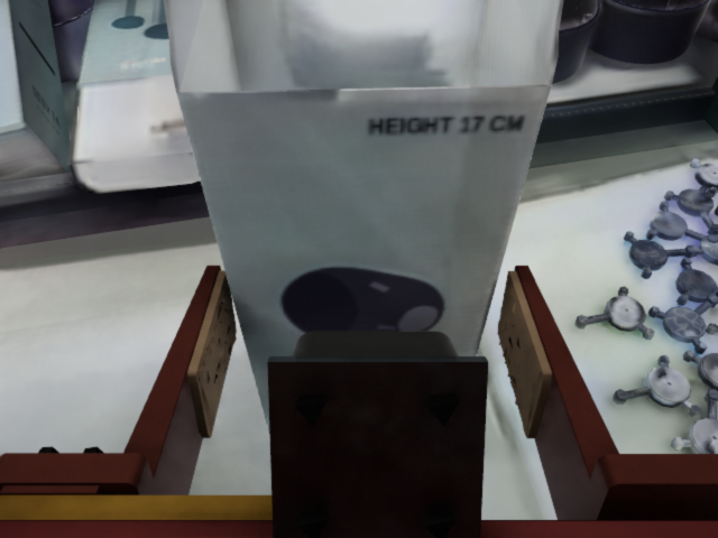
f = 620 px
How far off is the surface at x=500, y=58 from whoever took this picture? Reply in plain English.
The surface at x=500, y=58 has a depth from the camera of 148 mm.
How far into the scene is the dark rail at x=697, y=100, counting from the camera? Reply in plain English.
Seen from the camera, the dark rail at x=697, y=100 lies at a depth of 381 mm.
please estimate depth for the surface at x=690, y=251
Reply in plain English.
The depth of the surface at x=690, y=251 is 317 mm.
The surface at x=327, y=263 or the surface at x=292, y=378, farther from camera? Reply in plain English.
For the surface at x=327, y=263 versus the surface at x=292, y=378, the deeper object is the surface at x=327, y=263.
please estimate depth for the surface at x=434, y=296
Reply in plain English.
The distance between the lens and the surface at x=434, y=296 is 163 mm.
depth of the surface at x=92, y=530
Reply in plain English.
The depth of the surface at x=92, y=530 is 93 mm.
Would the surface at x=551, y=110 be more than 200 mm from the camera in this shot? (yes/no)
yes
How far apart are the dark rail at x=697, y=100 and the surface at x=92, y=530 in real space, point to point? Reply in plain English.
The vector from the dark rail at x=697, y=100 to the surface at x=92, y=530 has a length of 408 mm.
